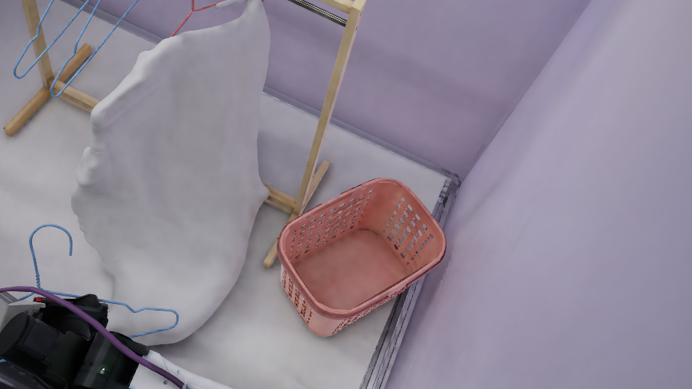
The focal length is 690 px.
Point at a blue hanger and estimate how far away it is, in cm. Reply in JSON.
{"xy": [31, 249], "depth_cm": 98.0}
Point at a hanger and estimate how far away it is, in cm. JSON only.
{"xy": [14, 73], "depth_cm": 108.4}
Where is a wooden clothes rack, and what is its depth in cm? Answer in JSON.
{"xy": [345, 48], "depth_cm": 98.8}
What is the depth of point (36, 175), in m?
1.39
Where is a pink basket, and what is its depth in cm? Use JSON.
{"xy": [331, 287], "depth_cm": 136.0}
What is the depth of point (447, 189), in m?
1.59
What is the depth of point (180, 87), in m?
1.15
